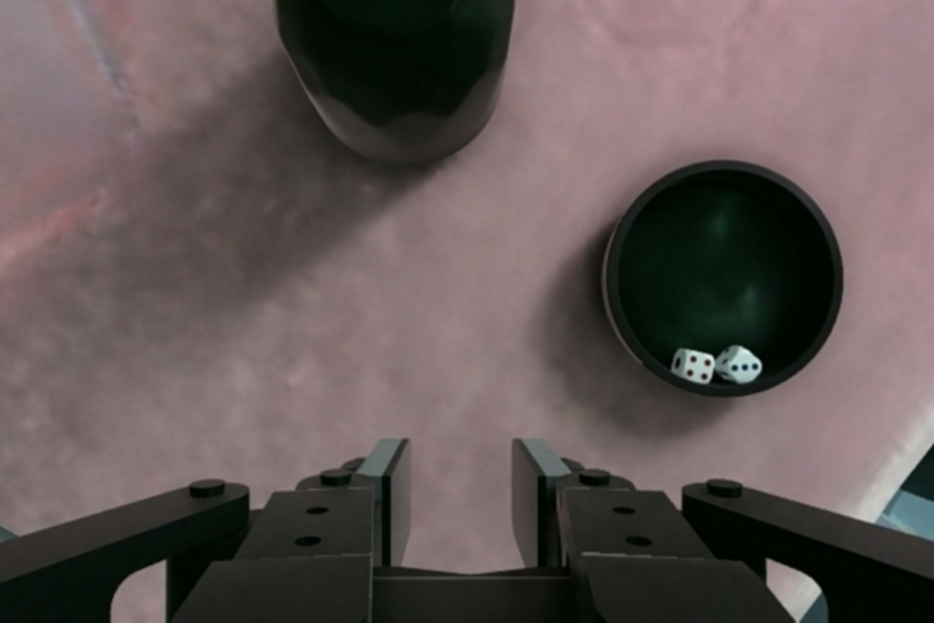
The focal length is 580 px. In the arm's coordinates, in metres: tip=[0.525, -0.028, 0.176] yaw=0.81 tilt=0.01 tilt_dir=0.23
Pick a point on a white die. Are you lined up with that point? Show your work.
White die: pixel (696, 361)
Spot straight below the gripper: (457, 421)
Gap right in the image ≈ 0.085 m
Gap up in the image ≈ 0.024 m
Image right, in the arm's axes = (cos(yaw), sin(yaw)) = (cos(0.81), sin(0.81)) = (0.689, 0.724)
Image up, in the arm's axes = (-sin(yaw), cos(yaw)) = (-0.724, 0.689)
Move = gap right · image right + gap up · image up = 0.085 · (0.689, 0.724) + 0.024 · (-0.724, 0.689) = (0.041, 0.078) m
New position = tip + move = (0.525, -0.028) + (0.041, 0.078) = (0.566, 0.050) m
Distance to move = √(0.041² + 0.078²) = 0.088 m
Lined up (within 0.02 m)? 0.088 ≥ 0.02, so no
